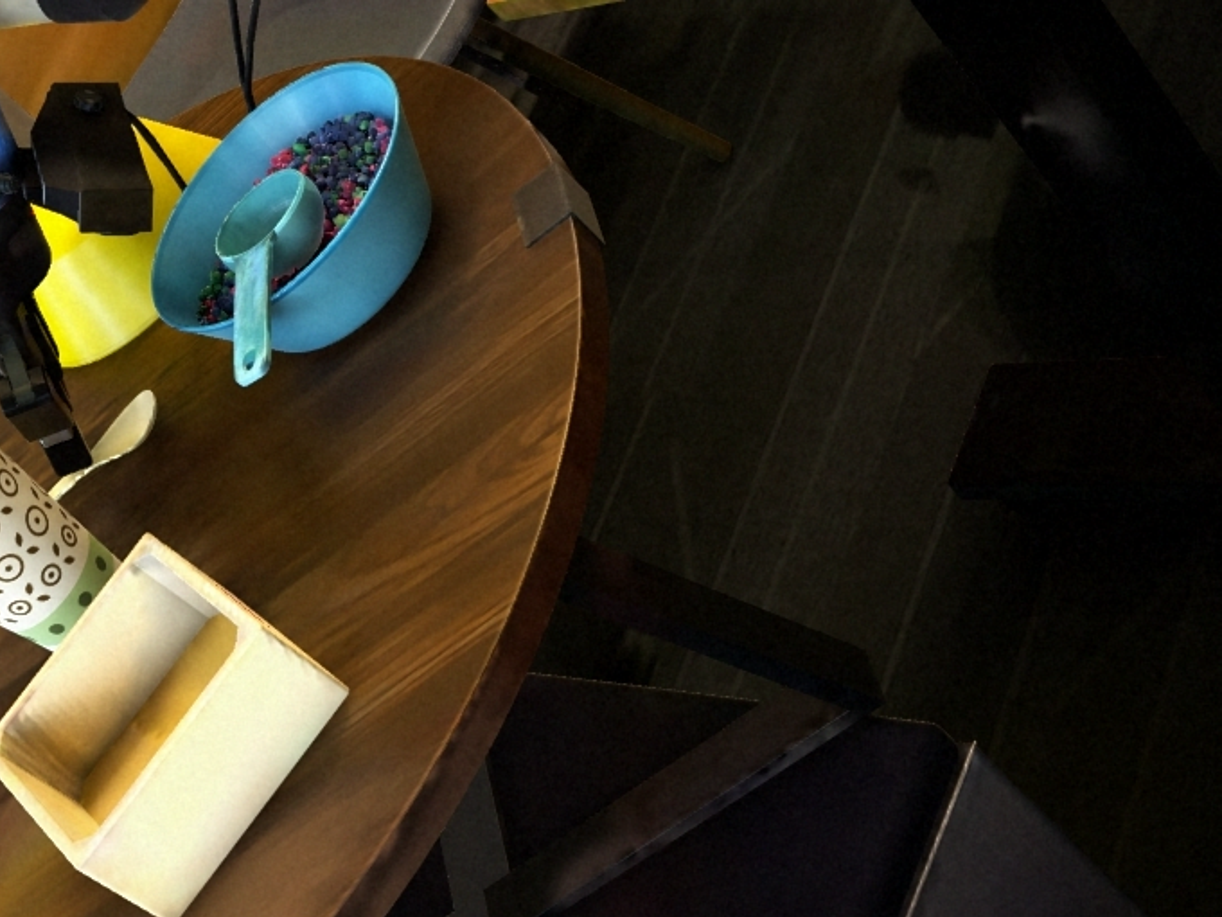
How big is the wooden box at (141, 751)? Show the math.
Actual span ≈ 13.4 cm
Edges: (63, 853), (251, 609)
Span in pixels = √((251 - 63)² + (853 - 609)²) = 308 px
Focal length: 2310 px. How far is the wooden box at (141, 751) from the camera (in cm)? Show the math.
Distance from the camera = focal length · actual span / span in pixels = 2310 · 13.4 / 308 = 100.5 cm
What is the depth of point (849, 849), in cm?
138.0
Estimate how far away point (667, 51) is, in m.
3.14
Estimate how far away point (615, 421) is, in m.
2.77
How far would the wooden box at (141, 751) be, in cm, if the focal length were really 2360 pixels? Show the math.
Distance from the camera = focal length · actual span / span in pixels = 2360 · 13.4 / 308 = 102.7 cm
